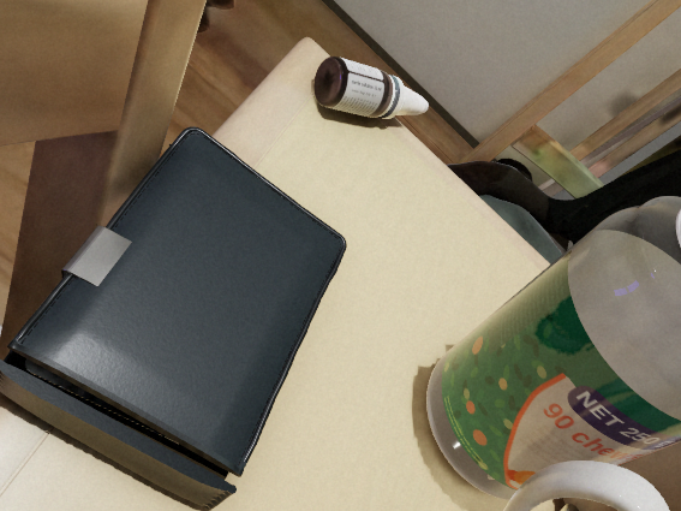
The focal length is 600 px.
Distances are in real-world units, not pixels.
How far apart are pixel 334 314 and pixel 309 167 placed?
80 mm

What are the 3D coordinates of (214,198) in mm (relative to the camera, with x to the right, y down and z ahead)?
(-47, -21, 227)

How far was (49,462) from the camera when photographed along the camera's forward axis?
18.3 centimetres

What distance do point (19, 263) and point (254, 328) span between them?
0.138 m

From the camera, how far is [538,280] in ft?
0.745

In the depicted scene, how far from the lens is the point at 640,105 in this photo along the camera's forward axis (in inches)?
35.96

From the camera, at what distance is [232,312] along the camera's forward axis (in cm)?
21.2

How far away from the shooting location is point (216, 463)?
0.191 m

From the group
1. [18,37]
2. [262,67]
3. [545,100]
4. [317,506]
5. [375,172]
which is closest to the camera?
[18,37]

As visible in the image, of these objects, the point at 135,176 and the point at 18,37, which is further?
the point at 135,176

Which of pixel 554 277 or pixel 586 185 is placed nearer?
pixel 554 277

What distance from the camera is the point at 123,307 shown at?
0.631 feet

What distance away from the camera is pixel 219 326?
0.679 feet

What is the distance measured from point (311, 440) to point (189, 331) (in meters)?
0.073

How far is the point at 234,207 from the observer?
230mm

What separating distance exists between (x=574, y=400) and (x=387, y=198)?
16.2 cm

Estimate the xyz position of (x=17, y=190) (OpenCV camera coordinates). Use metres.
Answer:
(-0.545, -0.109, 1.021)
